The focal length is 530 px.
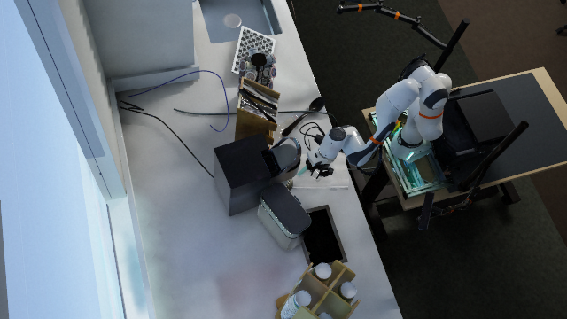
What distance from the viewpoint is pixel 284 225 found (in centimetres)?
222.3

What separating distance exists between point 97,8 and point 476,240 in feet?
8.785

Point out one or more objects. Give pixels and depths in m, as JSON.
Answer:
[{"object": "black rectangular slab", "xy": [493, 118], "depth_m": 2.737}]

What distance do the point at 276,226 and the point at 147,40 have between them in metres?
1.015

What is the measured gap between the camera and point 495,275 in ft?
11.194

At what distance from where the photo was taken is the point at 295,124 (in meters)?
2.674

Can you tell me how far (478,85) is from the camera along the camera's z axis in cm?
309.3

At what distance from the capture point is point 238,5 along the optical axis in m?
3.206

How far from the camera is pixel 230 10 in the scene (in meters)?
3.183

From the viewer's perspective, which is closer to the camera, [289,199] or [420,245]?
[289,199]

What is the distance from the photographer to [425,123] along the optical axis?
7.919ft

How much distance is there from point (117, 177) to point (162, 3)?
2.443 ft

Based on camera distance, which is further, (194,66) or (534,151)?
(534,151)

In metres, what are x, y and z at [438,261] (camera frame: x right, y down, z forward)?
(0.991, 0.652, 3.402)

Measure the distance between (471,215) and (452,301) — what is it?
2.016 ft

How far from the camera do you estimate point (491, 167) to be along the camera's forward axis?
2.861 m

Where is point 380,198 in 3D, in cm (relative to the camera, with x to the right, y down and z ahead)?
(61.9, 24.6, 340.5)
